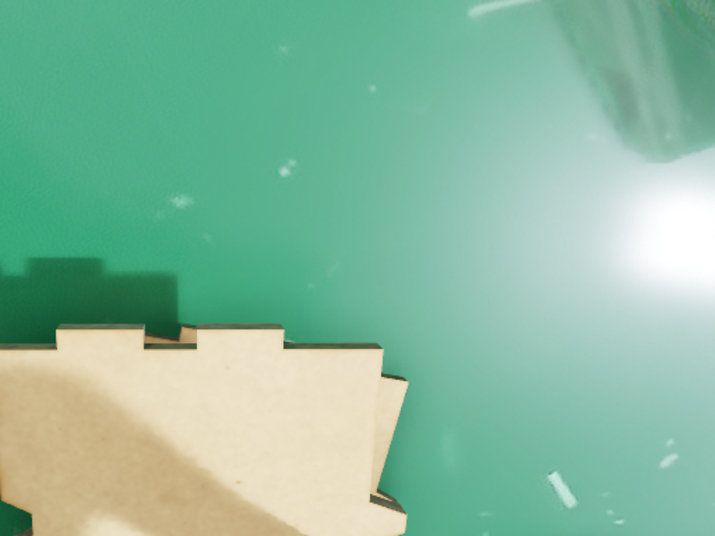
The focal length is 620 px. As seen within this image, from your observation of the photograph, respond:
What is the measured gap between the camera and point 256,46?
0.348ft

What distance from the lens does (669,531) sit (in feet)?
0.487

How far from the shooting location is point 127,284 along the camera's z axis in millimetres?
105

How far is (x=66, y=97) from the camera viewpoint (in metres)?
0.097

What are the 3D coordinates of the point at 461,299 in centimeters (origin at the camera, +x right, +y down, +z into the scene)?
(1.6, 0.7, 12.5)

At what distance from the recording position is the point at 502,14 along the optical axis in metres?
0.118

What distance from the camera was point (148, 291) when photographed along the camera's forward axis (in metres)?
0.106

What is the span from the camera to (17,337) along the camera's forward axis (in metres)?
0.100

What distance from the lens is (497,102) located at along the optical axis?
0.396 feet

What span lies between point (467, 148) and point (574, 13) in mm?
27

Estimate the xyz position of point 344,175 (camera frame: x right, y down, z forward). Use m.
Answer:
(-0.005, -0.016, 0.114)

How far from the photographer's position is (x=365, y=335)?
0.396 ft

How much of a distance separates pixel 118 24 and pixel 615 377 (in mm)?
113

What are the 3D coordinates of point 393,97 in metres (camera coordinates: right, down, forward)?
(0.003, -0.028, 0.115)
